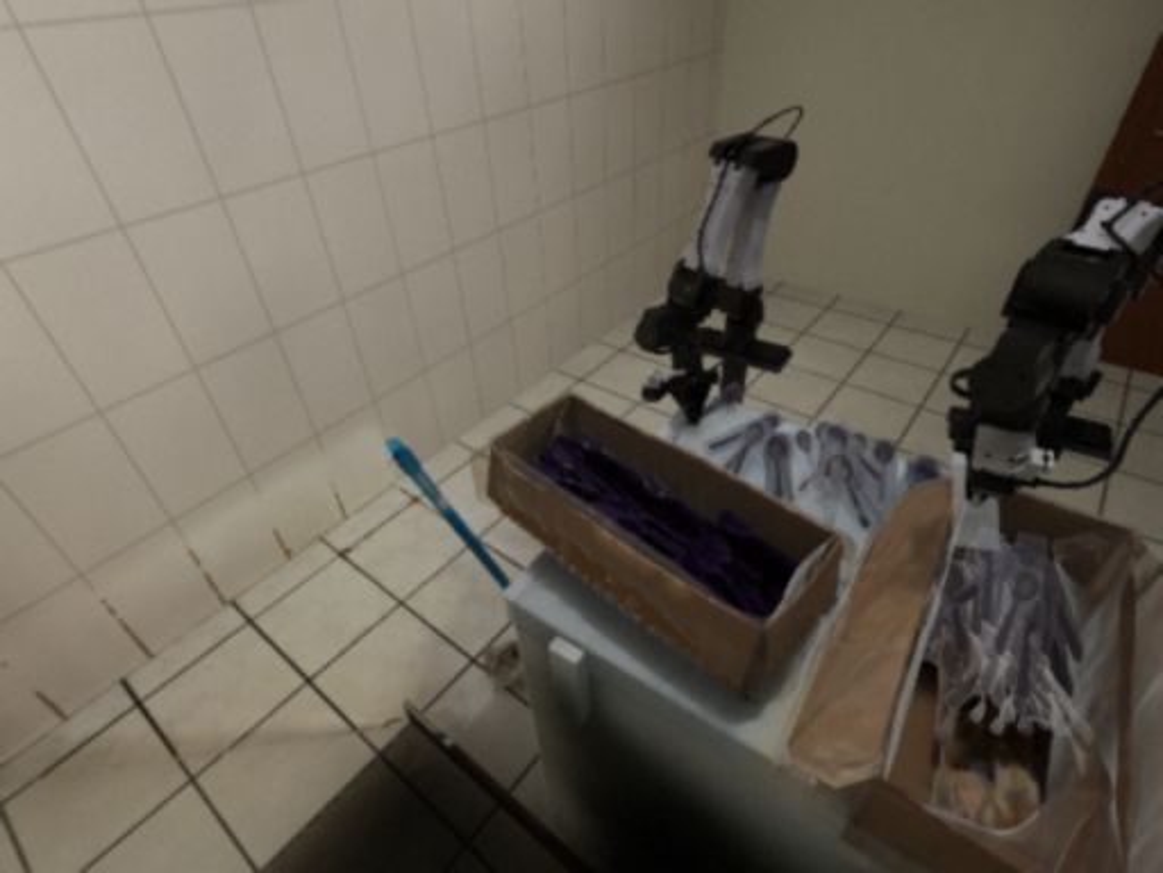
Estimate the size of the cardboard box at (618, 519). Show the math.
True size ~ 52.5 cm
Endpoints: (480, 445), (826, 631)
Size in pixels = sqrt((826 - 480)**2 + (631 - 445)**2) = 393 px
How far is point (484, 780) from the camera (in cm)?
149.5
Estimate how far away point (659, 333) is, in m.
1.063
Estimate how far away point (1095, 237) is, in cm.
61.1
